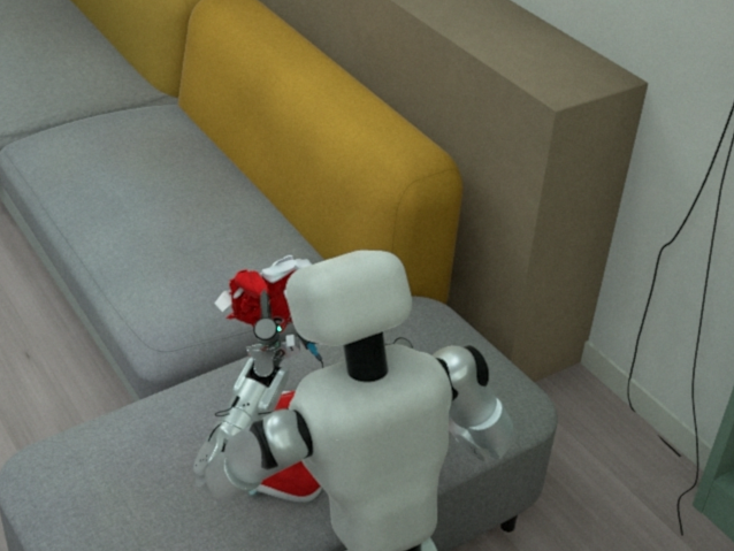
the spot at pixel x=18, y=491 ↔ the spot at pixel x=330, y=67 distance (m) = 1.40
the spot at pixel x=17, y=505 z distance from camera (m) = 2.17
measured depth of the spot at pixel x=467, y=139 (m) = 2.77
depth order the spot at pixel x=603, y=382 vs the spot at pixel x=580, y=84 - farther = spot at pixel x=603, y=382
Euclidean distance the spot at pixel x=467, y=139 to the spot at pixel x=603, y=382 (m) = 0.79
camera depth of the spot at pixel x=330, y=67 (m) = 2.99
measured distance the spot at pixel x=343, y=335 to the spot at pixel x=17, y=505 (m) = 0.87
